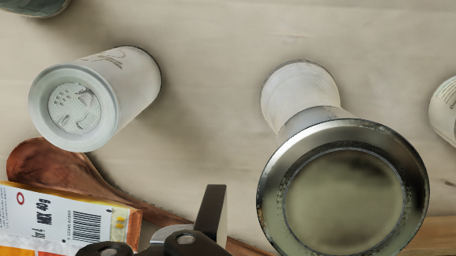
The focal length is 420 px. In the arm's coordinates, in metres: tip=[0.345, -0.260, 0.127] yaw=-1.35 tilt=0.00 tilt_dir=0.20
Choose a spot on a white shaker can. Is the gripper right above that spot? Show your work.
White shaker can: at (62, 112)
Going straight down, the gripper lands at: (320, 155)
Gap right in the image ≈ -0.140 m
Gap up in the image ≈ 0.014 m
Image right, in the arm's axes = (cos(yaw), sin(yaw)) = (cos(-1.35), sin(-1.35)) = (0.219, -0.976)
Image up, in the arm's axes = (-sin(yaw), cos(yaw)) = (0.976, 0.219)
Move = gap right × image right + gap up × image up = -0.140 × (0.219, -0.976) + 0.014 × (0.976, 0.219) = (-0.017, 0.140) m
Target = tip + move = (0.345, -0.260) + (-0.017, 0.140) = (0.328, -0.120) m
Length of the move = √((-0.017)² + 0.140²) = 0.141 m
Lined up (within 0.02 m)? 0.141 ≥ 0.02, so no
